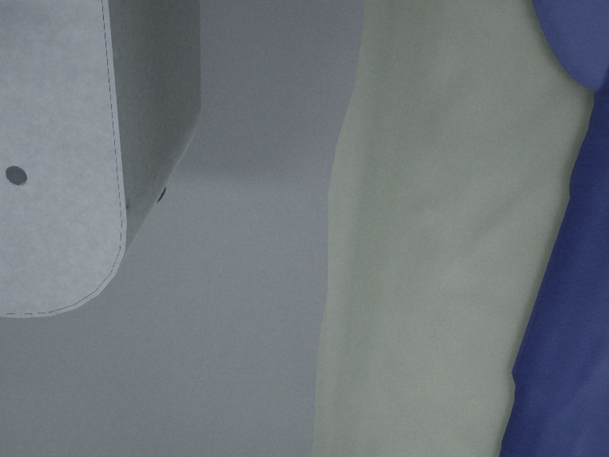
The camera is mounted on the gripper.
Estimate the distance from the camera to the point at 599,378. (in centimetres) 18.3 cm
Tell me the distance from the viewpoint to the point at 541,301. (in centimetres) 17.7 cm
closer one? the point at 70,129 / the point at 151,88 The point at 70,129
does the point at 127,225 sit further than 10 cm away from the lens Yes
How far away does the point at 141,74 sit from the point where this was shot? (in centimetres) 35.6 cm
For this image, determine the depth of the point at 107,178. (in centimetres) 33.3 cm
